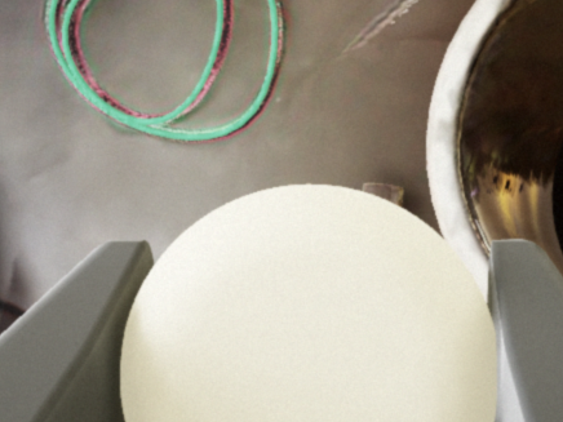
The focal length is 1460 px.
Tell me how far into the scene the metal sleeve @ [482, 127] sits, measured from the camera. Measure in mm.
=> 365 mm
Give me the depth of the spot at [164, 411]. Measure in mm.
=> 82 mm
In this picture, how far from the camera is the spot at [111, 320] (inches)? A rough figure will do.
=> 3 in
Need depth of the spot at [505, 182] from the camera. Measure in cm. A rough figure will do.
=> 39 cm
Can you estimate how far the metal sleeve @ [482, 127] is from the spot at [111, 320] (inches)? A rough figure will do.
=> 11 in
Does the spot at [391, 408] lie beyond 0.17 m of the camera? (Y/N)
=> N
